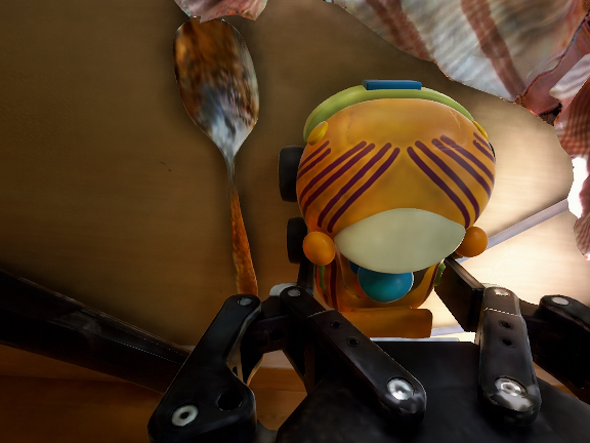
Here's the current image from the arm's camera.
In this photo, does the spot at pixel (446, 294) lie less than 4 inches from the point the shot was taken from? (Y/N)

N

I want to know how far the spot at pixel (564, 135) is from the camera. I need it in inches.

Its depth is about 5.6 inches.

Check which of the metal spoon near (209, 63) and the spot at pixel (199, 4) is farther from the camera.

It would be the metal spoon near (209, 63).

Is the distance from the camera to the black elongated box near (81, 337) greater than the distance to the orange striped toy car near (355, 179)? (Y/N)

Y

